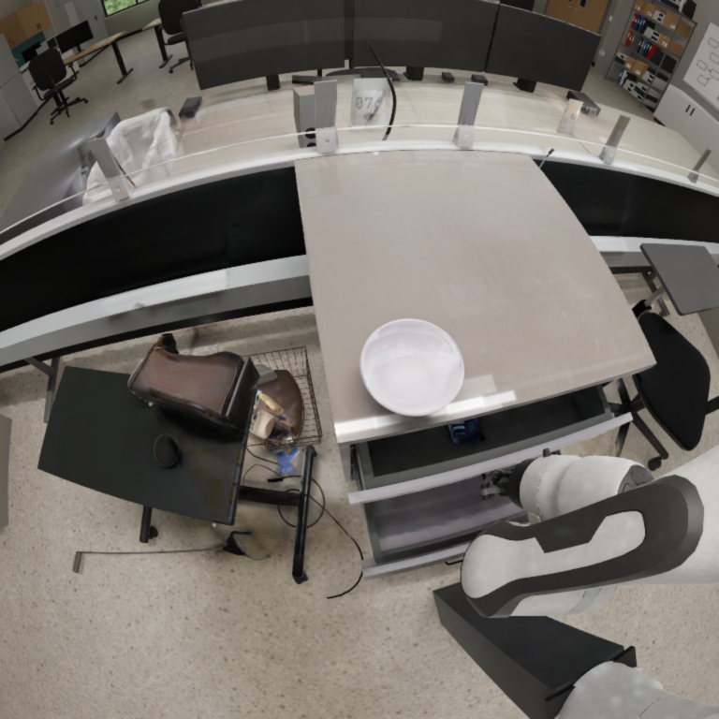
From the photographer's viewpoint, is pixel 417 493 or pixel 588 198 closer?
pixel 417 493

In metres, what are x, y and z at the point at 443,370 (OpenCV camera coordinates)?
(0.113, 0.014, 0.470)

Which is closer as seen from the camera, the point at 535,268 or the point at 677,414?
the point at 535,268

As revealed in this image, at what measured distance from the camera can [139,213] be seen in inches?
30.15

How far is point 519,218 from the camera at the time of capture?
65.1cm

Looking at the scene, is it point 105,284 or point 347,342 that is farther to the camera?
point 105,284

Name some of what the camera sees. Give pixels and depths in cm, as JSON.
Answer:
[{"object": "white bowl", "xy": [416, 371], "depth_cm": 49.2}, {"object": "black table", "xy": [102, 406], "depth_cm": 71.8}, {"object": "office chair", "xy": [682, 372], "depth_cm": 94.6}, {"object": "black mouse", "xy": [165, 446], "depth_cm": 65.0}]

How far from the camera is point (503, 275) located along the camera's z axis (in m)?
0.583

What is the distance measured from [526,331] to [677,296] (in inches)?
38.39

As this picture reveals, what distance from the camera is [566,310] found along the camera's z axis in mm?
558

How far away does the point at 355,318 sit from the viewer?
0.538m

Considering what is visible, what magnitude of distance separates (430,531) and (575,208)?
116.4 centimetres

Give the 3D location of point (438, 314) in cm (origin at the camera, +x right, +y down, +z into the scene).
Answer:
(12.4, -7.1, 54.5)

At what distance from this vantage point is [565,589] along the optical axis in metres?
0.186

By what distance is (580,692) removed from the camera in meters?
0.274

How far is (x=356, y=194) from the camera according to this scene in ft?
2.168

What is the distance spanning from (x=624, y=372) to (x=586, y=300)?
154 millimetres

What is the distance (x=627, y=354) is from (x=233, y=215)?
97.8 cm
